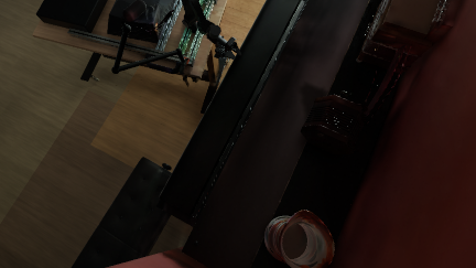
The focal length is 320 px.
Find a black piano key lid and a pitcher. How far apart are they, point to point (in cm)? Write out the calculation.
Black piano key lid: at (197, 178), depth ≈ 158.4 cm
Pitcher: at (305, 239), depth ≈ 100.2 cm
Gap in the image plane ≈ 37.6 cm
Depth gap = 158.4 - 100.2 = 58.2 cm
Total distance = √(gap in the image plane² + depth gap²) = √(37.6² + 58.2²) = 69.3 cm
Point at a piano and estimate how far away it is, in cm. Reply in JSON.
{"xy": [238, 200], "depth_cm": 106.9}
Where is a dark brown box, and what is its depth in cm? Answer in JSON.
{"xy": [413, 21], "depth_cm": 95.5}
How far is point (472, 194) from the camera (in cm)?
47.1
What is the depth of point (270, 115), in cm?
115.0
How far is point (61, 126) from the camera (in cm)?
269.3
